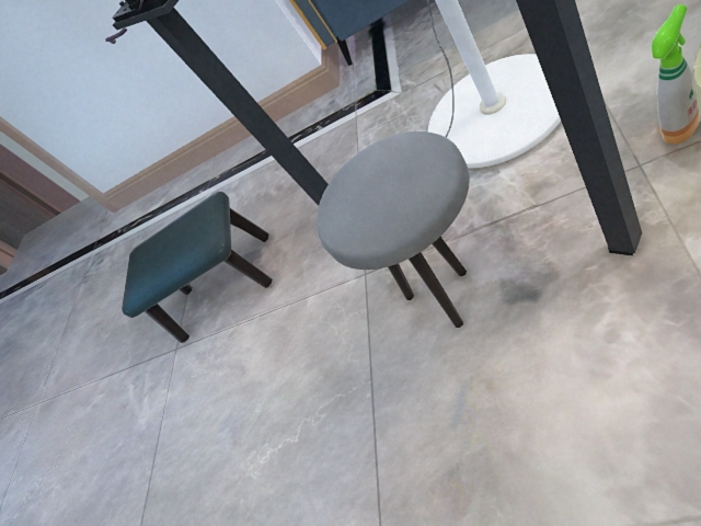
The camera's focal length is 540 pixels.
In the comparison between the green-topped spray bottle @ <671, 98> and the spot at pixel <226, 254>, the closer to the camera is the green-topped spray bottle @ <671, 98>.
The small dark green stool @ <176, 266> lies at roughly 1.340 meters from the camera.
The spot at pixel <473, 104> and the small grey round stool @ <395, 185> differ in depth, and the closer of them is the small grey round stool @ <395, 185>.
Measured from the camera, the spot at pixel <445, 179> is 0.849 meters away.
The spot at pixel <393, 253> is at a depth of 0.836 meters.
